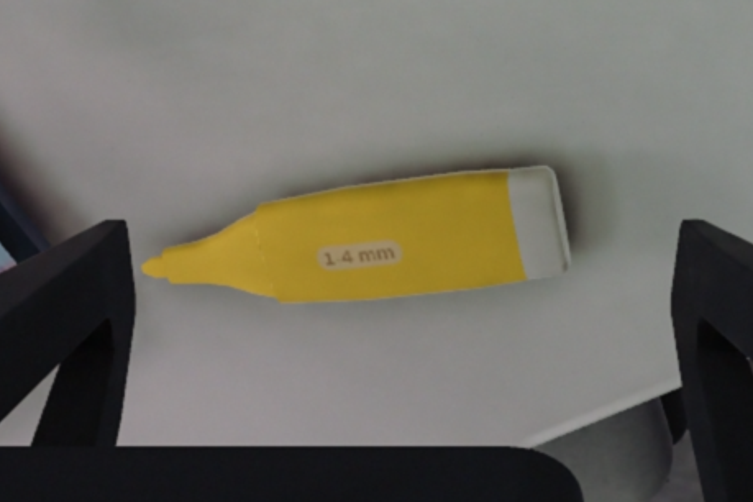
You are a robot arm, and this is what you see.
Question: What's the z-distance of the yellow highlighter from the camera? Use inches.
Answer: Maybe 12 inches.

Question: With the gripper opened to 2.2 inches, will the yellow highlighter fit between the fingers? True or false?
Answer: True

